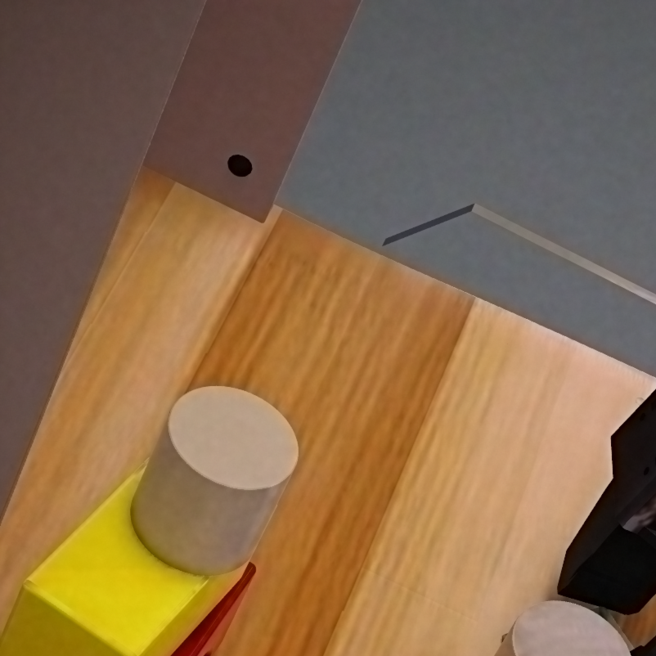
How long is the wooden cylinder located at [219, 505] in reality? -> 40 millimeters
how wide the wooden cylinder located at [219, 505] is? -> 28 millimeters
What is the depth value of the yellow block located at [117, 638]? -> 568 millimeters
Measure how far the yellow block located at [117, 638] and the wooden cylinder located at [219, 505] are from each other. -> 34 millimeters
